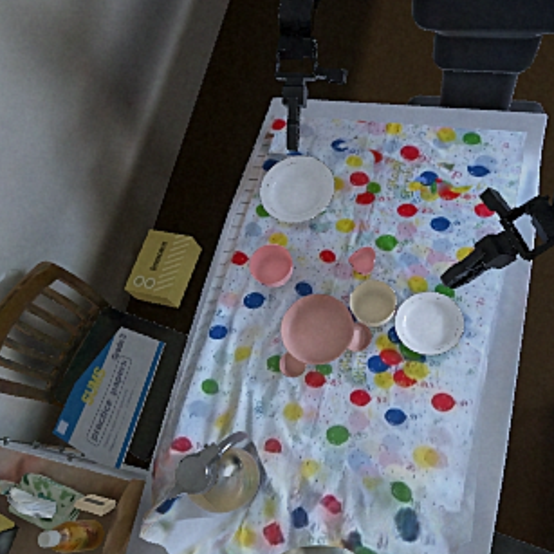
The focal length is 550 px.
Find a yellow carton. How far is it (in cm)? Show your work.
Location: (161, 282)
Endpoints: (150, 301), (176, 234)
Size in pixels = √((176 - 150)² + (301 - 234)²) = 72 px
Real size ≈ 28.8 cm
Distance from the camera = focal length × real size / size in pixels = 550 × 28.8 / 72 = 220.0 cm
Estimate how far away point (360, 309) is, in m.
1.337
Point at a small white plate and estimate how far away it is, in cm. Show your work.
Location: (430, 311)
Endpoints: (395, 323), (463, 323)
Size in pixels = 463 - 395 = 68 px
Real size ≈ 15.0 cm
Distance from the camera = focal length × real size / size in pixels = 550 × 15.0 / 68 = 121.3 cm
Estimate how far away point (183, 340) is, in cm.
177.4
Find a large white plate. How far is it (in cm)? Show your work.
Location: (287, 183)
Endpoints: (263, 206), (331, 171)
Size in pixels = √((331 - 263)² + (206 - 171)²) = 76 px
Real size ≈ 19.8 cm
Distance from the camera = focal length × real size / size in pixels = 550 × 19.8 / 76 = 143.3 cm
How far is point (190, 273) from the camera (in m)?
2.296
